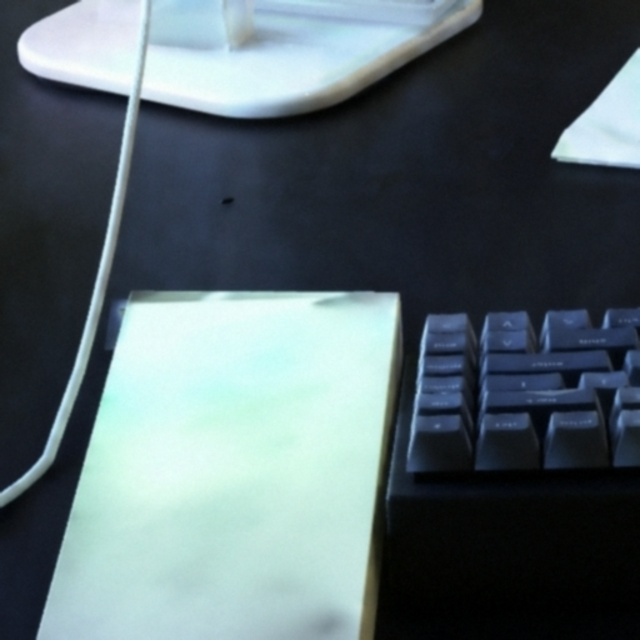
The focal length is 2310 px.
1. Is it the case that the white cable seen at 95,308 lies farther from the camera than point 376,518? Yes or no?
Yes
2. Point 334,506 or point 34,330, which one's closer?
Point 334,506
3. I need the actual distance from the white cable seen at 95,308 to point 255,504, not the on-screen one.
Around 140 millimeters
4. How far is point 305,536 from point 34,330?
Around 211 millimeters
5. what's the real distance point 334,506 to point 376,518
Around 13 millimeters
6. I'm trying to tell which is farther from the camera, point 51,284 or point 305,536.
Point 51,284
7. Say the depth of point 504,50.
Around 1028 millimeters
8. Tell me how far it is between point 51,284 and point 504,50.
Around 278 millimeters
